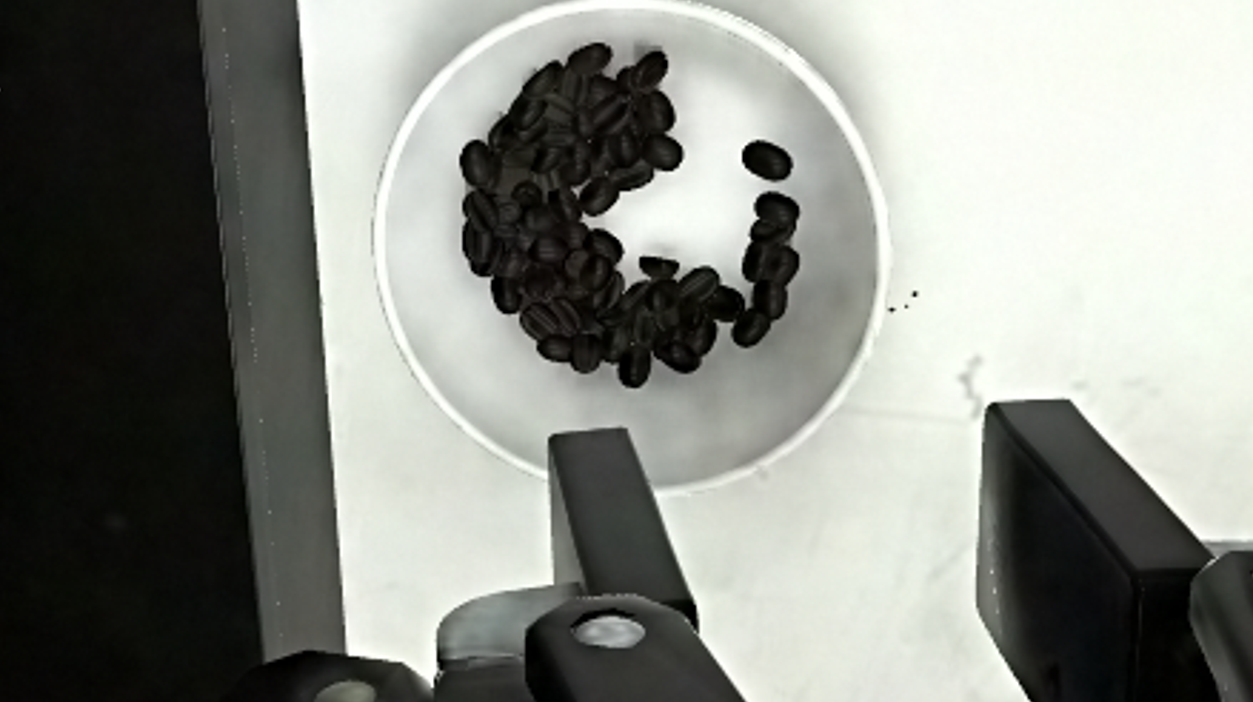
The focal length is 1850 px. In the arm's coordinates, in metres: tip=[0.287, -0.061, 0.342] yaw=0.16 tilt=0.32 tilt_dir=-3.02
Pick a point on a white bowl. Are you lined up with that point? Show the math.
White bowl: pixel (429, 281)
Going straight down, the gripper lands at: (949, 10)
Gap right in the image ≈ -0.117 m
Gap up in the image ≈ -0.057 m
Image right, in the arm's axes = (cos(yaw), sin(yaw)) = (cos(0.16), sin(0.16)) = (0.987, 0.159)
Image up, in the arm's axes = (-sin(yaw), cos(yaw)) = (-0.159, 0.987)
Move = gap right × image right + gap up × image up = -0.117 × (0.987, 0.159) + (-0.057) × (-0.159, 0.987) = (-0.106, -0.075) m
Target = tip + move = (0.287, -0.061) + (-0.106, -0.075) = (0.181, -0.136) m
Distance to move = √((-0.106)² + (-0.075)²) = 0.130 m
Lined up (within 0.02 m)? 0.130 ≥ 0.02, so no
